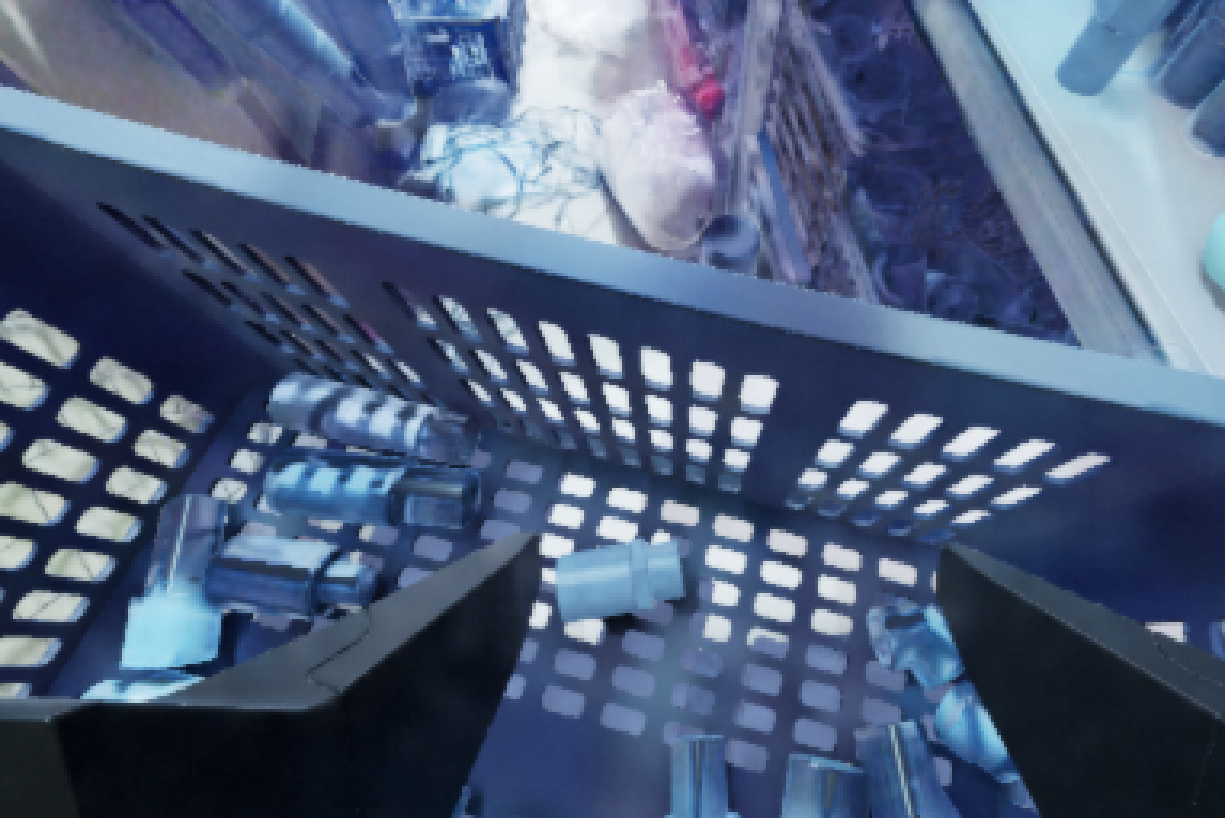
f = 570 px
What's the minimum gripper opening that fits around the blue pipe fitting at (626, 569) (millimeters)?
29 millimeters.

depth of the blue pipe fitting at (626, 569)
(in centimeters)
25.6 centimeters.

